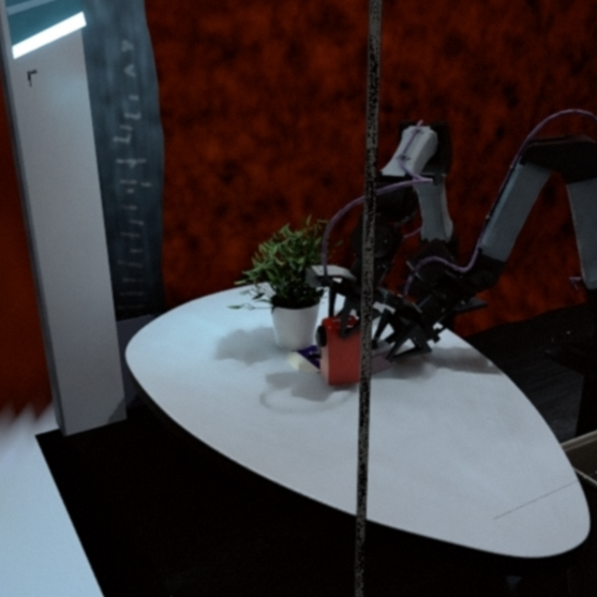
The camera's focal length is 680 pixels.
In camera coordinates, pixel [63, 500] has a depth of 1.39 meters.
Along the camera's viewing axis, pixel [199, 545] is 1.27 meters out.
Looking through the camera, the green plant located at [293, 301] is about 1.36 meters away.
Pixel [124, 338] has a depth from the camera of 1.67 meters.
